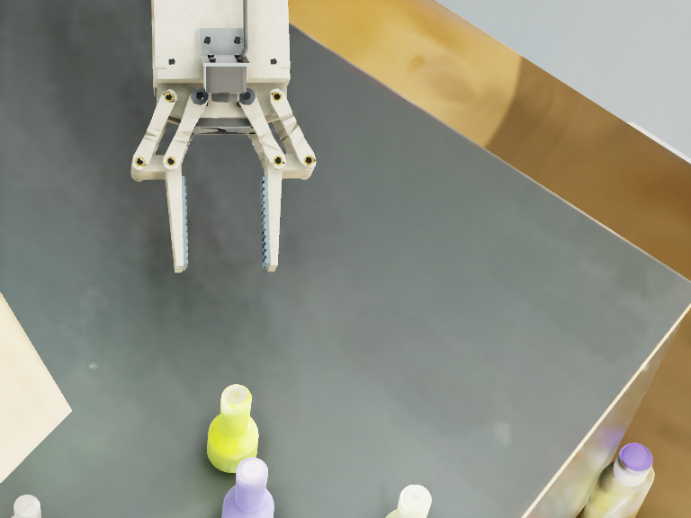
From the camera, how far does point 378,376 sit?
1.191 metres

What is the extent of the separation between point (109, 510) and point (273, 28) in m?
0.304

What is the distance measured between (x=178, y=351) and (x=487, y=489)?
20.7cm

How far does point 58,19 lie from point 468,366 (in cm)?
37.6

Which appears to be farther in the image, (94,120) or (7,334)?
(94,120)

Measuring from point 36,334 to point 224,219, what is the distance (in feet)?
0.474

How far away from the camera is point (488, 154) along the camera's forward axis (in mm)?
1290

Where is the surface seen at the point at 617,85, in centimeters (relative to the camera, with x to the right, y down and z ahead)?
(38.2, -24.3, 270.8)

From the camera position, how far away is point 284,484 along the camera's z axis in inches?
45.14

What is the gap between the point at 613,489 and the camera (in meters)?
1.418

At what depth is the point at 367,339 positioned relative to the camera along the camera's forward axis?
47.44 inches

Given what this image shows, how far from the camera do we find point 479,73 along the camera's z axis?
1715 millimetres

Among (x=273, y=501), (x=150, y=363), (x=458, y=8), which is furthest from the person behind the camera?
(x=458, y=8)

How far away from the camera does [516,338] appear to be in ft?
3.986

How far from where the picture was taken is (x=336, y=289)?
48.14 inches

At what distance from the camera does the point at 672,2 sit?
2801 millimetres

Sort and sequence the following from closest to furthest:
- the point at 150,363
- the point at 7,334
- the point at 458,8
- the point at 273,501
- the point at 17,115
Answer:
the point at 7,334 < the point at 273,501 < the point at 150,363 < the point at 17,115 < the point at 458,8

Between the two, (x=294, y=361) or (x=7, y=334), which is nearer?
(x=7, y=334)

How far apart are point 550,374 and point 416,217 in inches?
5.50

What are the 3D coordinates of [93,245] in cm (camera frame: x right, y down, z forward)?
(-16.0, -0.9, 122.4)

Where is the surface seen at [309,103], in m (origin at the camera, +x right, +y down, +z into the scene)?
(-0.024, -0.105, 1.299)

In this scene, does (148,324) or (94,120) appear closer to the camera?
(148,324)

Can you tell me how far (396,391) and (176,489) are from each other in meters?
0.150
